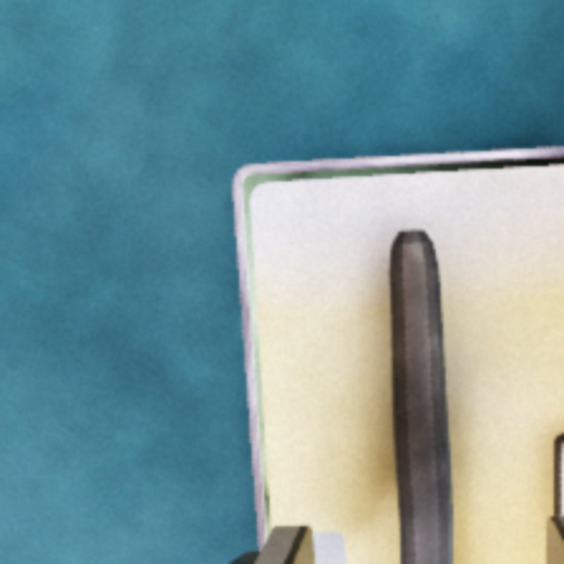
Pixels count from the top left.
How far away does the surface at x=69, y=419 sit from the point where this was shot? (Unit: cm)
18.0 cm.
Measure the straight-line distance from the surface at x=275, y=283 to the surface at x=69, y=419. (Unit: cm)
5.5 cm.
I need to know if the surface at x=142, y=187 is closer than 40 cm to the camera.
Yes.
What's the as-the-crow-flies distance from the surface at x=245, y=524 to the surface at x=386, y=6? (Unit: cm)
11.3 cm.
